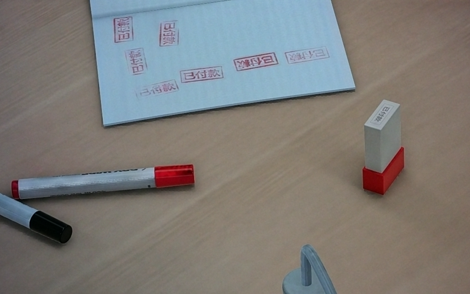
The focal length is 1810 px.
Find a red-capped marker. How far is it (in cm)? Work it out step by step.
Position in the image: (75, 186)
Endpoints: (11, 189), (155, 177)
Size in pixels = √((155 - 11)² + (189 - 177)²) = 144 px
Physical size ≈ 11.5 cm
Distance = focal length × physical size / size in pixels = 1810 × 11.5 / 144 = 144.5 cm
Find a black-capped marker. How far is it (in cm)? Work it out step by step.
Position in the image: (10, 210)
Endpoints: (11, 219), (19, 201)
Size in pixels = √((19 - 11)² + (219 - 201)²) = 20 px
Physical size ≈ 1.6 cm
Distance = focal length × physical size / size in pixels = 1810 × 1.6 / 20 = 144.8 cm
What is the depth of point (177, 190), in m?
1.44
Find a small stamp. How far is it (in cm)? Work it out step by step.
Position in the image: (379, 151)
Endpoints: (382, 194), (386, 100)
Size in pixels = √((386 - 382)² + (194 - 100)²) = 94 px
Physical size ≈ 7.5 cm
Distance = focal length × physical size / size in pixels = 1810 × 7.5 / 94 = 144.4 cm
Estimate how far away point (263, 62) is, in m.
1.55
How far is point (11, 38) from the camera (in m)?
1.61
